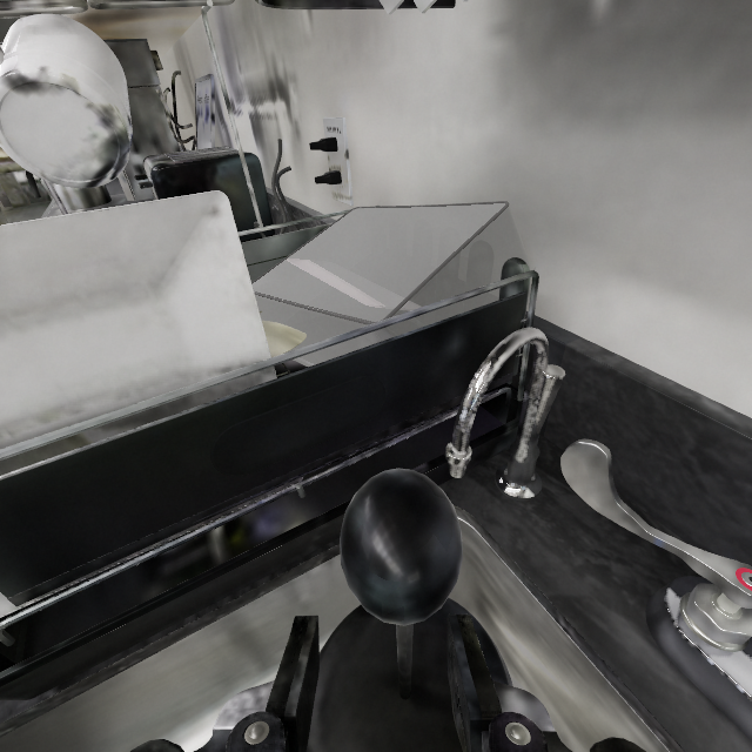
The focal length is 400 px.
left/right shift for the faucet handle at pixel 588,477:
right by 12.4 centimetres
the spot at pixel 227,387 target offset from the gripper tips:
left by 8.5 centimetres / up by 7.4 centimetres / forward by 9.7 centimetres
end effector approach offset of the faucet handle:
10.7 centimetres
